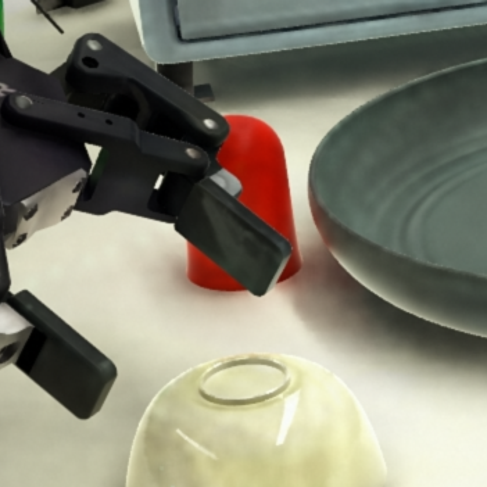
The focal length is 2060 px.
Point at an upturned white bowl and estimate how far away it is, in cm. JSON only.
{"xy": [212, 477], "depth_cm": 60.6}
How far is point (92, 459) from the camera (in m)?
0.667
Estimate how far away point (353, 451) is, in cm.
62.3
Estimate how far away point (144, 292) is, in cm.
78.2
